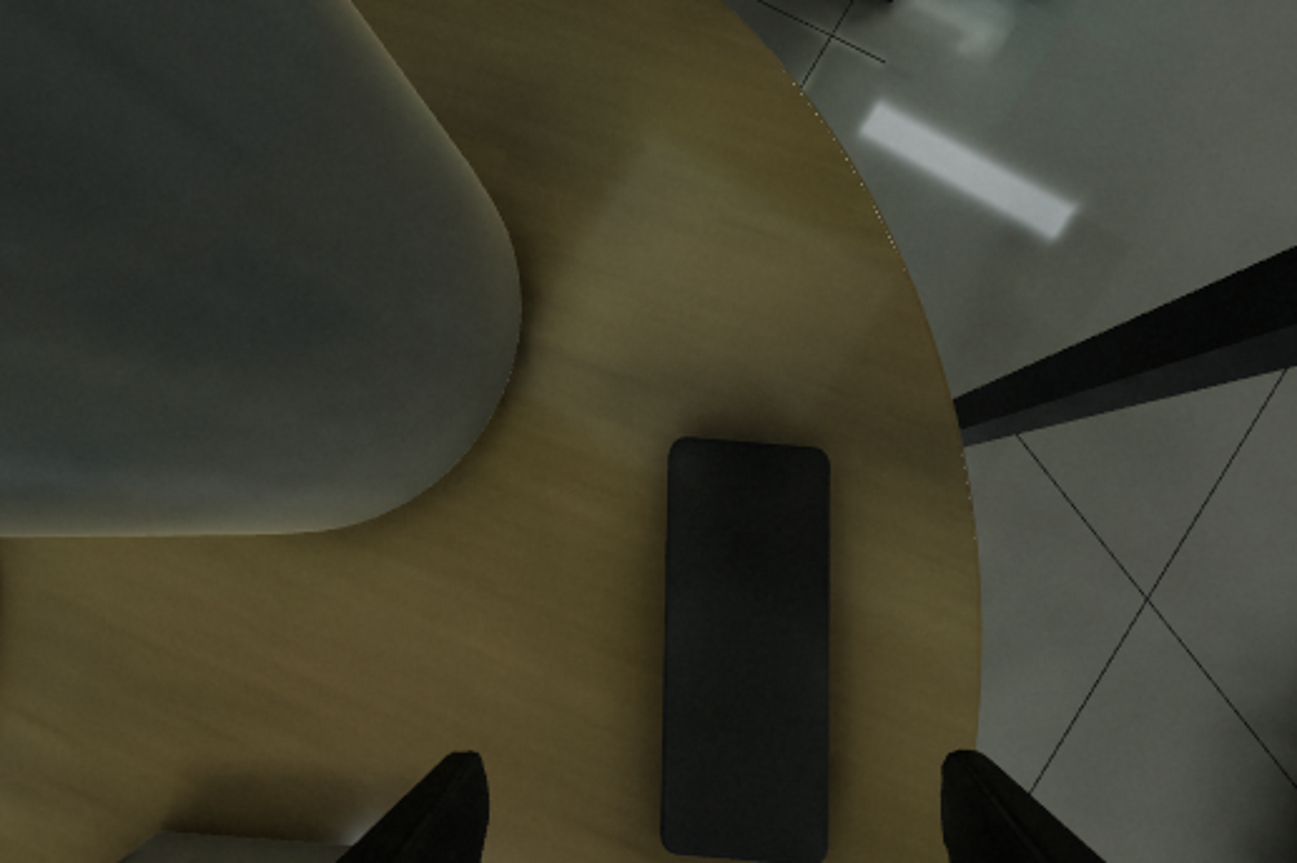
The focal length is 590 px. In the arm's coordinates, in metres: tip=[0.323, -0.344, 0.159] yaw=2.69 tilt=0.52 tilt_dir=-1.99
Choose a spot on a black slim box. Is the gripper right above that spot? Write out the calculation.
Black slim box: pixel (726, 570)
Going straight down, the gripper lands at: (705, 661)
Offset right in the image ≈ 0.006 m
Offset up in the image ≈ 0.026 m
Image right, in the arm's axes = (cos(yaw), sin(yaw)) = (cos(2.69), sin(2.69)) = (-0.900, 0.436)
Image up, in the arm's axes = (-sin(yaw), cos(yaw)) = (-0.436, -0.900)
Move = offset right * image right + offset up * image up = 0.006 * (-0.900, 0.436) + 0.026 * (-0.436, -0.900) = (-0.017, -0.021) m
New position = tip + move = (0.323, -0.344) + (-0.017, -0.021) = (0.306, -0.365) m
Distance to move = sqrt((-0.017)^2 + (-0.021)^2) = 0.027 m
Lined up (within 0.02 m)? 0.027 >= 0.02, so no
